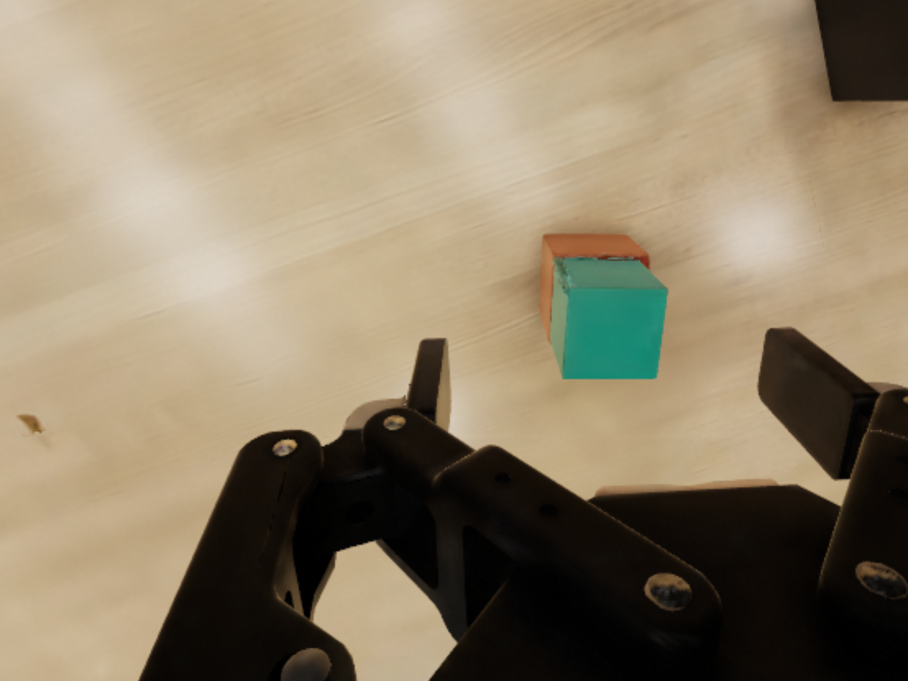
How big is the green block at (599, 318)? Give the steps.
Real size ≈ 5.5 cm
Edge pixels: (551, 316), (663, 322)
Size in the image = √((663 − 551)² + (322 − 316)²) = 112 px
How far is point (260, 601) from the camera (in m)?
0.07
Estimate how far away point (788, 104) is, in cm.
32.2
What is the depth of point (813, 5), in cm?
30.7
